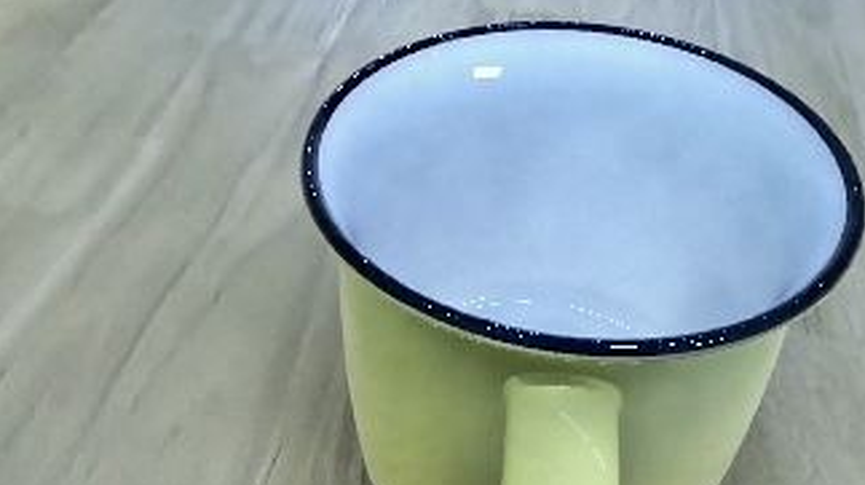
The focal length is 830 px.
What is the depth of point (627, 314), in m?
0.22
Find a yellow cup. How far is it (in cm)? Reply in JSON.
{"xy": [491, 266], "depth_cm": 21.6}
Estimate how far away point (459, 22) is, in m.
0.35
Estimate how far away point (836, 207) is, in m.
0.14
